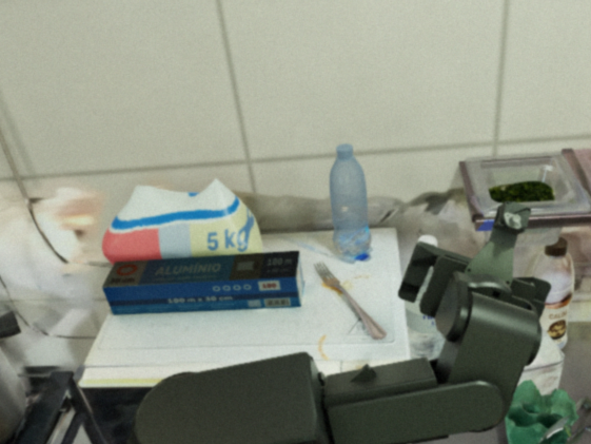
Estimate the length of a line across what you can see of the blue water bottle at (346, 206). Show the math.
Real size: about 6.1 cm
Opposite edges: (331, 208), (367, 205)
Size in the image = sqrt((367 - 331)^2 + (208 - 205)^2) = 36 px
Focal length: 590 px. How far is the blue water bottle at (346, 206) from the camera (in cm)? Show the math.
Depth = focal length * real size / size in the image = 590 * 6.1 / 36 = 100.0 cm
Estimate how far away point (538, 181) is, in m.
1.045
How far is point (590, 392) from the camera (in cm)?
111.4
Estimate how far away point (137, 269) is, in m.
1.012
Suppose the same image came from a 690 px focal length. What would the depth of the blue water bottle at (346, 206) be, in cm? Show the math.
Depth = focal length * real size / size in the image = 690 * 6.1 / 36 = 116.9 cm
